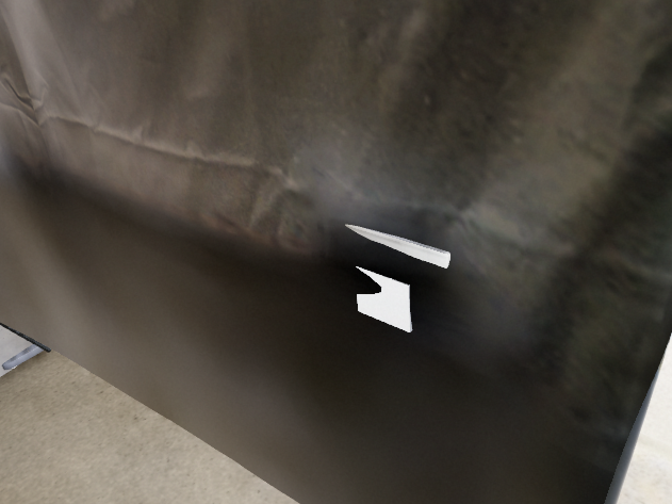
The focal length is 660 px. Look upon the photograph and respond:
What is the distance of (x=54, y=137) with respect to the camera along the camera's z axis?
85.8cm

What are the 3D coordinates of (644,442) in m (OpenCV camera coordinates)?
(0.696, 0.429, 1.482)

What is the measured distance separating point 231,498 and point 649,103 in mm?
1288

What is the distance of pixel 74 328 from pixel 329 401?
612 millimetres

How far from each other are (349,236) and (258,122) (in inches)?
5.33

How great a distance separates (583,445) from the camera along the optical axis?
0.56 metres

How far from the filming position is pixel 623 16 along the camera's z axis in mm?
397

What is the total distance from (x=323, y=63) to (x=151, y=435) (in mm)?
1322

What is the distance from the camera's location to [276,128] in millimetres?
598

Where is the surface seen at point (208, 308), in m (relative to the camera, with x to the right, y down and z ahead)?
(-0.160, 0.071, 0.820)

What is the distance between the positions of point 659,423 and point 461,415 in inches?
43.67

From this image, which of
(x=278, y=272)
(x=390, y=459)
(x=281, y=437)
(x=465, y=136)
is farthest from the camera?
(x=281, y=437)

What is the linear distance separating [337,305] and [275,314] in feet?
0.33

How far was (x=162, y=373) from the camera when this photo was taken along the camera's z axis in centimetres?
102.4

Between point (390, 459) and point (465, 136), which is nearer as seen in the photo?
point (465, 136)

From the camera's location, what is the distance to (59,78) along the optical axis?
2.559 ft

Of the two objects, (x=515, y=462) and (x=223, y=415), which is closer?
(x=515, y=462)

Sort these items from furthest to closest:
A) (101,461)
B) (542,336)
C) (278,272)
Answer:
(101,461), (278,272), (542,336)

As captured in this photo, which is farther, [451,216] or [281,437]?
[281,437]

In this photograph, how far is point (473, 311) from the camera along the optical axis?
551mm

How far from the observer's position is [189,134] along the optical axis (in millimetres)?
678

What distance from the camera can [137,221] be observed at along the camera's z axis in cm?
82.4

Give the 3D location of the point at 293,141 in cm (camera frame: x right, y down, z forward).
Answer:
(-3.8, -10.0, 59.2)
